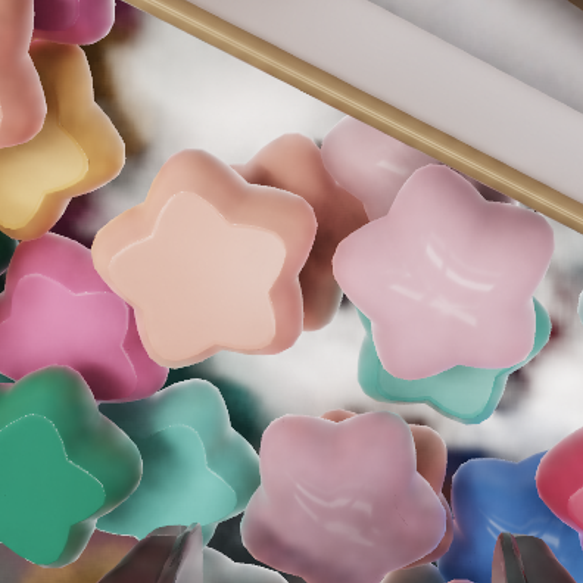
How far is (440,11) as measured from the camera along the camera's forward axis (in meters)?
0.156

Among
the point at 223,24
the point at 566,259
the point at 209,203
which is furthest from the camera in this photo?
the point at 566,259

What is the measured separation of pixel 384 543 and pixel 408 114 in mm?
56

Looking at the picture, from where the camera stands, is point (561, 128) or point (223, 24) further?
point (561, 128)

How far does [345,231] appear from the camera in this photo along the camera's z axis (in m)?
0.152

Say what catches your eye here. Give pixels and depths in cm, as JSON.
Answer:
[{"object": "puffy star", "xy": [371, 517], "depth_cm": 14.6}]

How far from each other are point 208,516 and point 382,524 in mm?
26

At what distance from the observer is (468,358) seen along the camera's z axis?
0.460 ft

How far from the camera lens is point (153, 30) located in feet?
0.519

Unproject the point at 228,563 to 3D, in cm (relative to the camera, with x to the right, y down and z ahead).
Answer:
(-0.8, 3.5, 17.4)

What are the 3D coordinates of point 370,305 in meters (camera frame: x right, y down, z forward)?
(0.008, 0.001, 0.140)

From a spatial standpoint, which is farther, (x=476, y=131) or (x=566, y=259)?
(x=566, y=259)

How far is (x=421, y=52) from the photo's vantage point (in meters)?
0.140

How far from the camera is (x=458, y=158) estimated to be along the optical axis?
11.0 centimetres

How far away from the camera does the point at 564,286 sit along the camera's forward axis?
164 mm

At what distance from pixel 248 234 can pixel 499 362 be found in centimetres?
3.0

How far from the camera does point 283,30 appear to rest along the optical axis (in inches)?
4.58
